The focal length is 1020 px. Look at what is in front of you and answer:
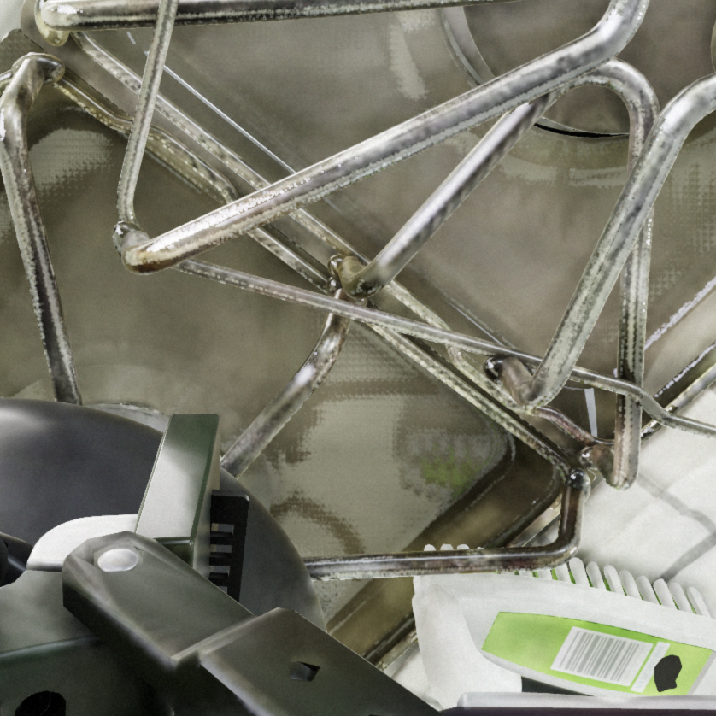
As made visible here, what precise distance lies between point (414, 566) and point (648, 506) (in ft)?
0.280

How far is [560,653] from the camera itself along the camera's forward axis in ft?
1.062

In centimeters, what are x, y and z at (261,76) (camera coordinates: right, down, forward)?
(-2.8, -8.1, 29.1)

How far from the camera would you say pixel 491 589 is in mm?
315

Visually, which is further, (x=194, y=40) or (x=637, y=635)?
(x=637, y=635)

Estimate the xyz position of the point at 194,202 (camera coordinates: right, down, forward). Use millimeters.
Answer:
(-49, -47, 308)

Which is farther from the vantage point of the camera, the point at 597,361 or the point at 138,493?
the point at 597,361

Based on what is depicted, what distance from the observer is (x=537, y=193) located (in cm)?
30.8

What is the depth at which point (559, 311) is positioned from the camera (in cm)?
32.7

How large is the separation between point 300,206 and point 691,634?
0.198 metres

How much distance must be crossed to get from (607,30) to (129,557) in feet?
0.465

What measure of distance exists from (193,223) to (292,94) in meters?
0.093

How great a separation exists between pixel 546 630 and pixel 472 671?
42mm

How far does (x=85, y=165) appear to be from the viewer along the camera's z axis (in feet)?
0.990

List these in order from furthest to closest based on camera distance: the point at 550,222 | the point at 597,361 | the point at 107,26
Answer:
the point at 597,361
the point at 550,222
the point at 107,26

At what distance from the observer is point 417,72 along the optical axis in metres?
0.289

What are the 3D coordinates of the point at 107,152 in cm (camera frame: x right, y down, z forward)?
(-7.4, -6.1, 30.0)

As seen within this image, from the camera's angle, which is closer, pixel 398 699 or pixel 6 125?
pixel 398 699

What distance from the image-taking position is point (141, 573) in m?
0.106

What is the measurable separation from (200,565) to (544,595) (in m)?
0.208

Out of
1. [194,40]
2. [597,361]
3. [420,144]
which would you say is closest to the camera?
[420,144]

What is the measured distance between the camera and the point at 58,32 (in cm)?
25.7

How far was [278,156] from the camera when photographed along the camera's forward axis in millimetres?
300
